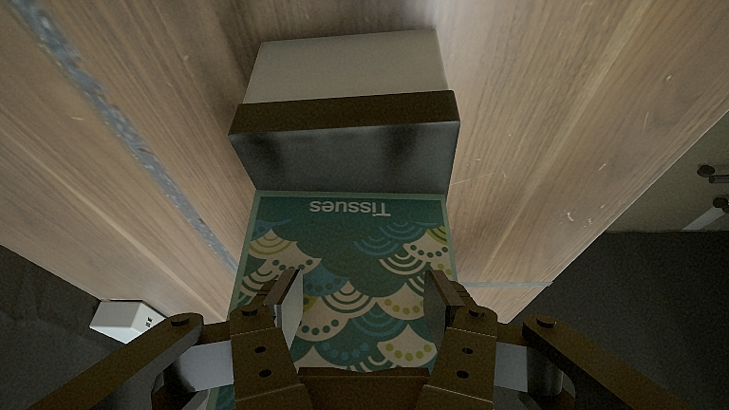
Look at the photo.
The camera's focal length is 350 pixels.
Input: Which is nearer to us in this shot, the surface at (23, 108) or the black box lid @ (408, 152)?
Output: The black box lid @ (408, 152).
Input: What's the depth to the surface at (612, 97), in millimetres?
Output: 255 millimetres.
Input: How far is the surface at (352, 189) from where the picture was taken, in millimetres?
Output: 207 millimetres.
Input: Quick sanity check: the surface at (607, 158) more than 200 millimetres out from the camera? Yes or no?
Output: Yes.
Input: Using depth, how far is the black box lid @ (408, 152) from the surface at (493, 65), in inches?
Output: 4.2 inches.
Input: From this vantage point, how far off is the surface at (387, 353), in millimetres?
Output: 155 millimetres.
